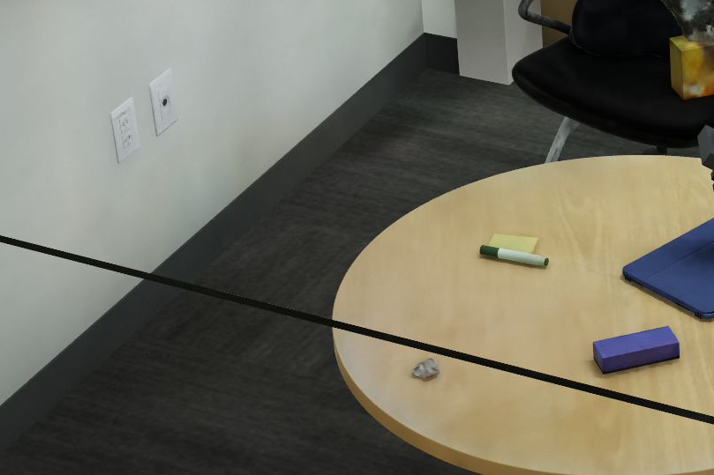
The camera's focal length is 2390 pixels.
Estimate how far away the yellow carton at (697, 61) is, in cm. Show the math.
Real span ≈ 11.3 cm
Edge pixels: (697, 42), (699, 96)
Span in pixels = √((699 − 697)² + (96 − 42)²) = 54 px
Depth = focal length × real span ÷ span in pixels = 2390 × 11.3 ÷ 54 = 500.1 cm
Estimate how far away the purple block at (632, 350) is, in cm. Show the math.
Real span ≈ 13.0 cm
Edge pixels: (594, 359), (678, 340)
Span in pixels = √((678 − 594)² + (359 − 340)²) = 86 px
Depth = focal length × real span ÷ span in pixels = 2390 × 13.0 ÷ 86 = 361.3 cm
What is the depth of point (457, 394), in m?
3.589
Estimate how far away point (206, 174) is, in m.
5.235
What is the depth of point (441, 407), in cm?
356.3
